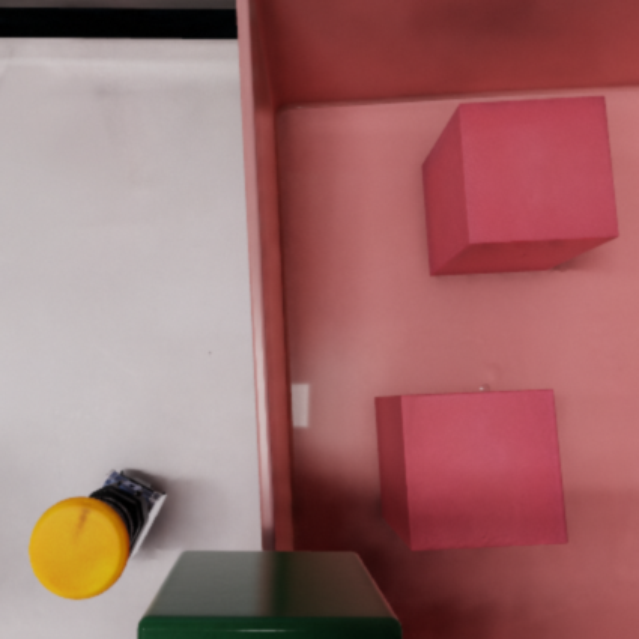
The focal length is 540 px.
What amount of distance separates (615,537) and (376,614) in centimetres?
22.5

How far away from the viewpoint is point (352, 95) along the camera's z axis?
0.957 ft

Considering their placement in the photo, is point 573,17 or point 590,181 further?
point 573,17

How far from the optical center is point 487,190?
230mm

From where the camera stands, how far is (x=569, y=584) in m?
0.27

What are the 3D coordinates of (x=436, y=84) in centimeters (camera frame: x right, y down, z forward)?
(5.8, -11.8, 29.1)

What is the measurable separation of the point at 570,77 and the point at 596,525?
0.23m

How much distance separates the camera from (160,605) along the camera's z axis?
0.323ft

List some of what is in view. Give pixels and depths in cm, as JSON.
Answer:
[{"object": "pink cube", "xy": [496, 205], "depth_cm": 23.0}]

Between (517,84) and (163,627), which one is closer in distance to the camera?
(163,627)

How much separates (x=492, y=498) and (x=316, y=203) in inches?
6.48

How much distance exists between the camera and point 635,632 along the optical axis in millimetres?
267

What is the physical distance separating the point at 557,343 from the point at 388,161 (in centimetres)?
12.7

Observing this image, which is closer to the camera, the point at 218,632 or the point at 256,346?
the point at 218,632

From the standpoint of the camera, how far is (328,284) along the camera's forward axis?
281mm

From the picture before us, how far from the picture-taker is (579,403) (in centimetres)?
28.1

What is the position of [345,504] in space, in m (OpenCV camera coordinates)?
(0.011, 0.093, 0.264)

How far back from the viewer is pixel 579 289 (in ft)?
0.95
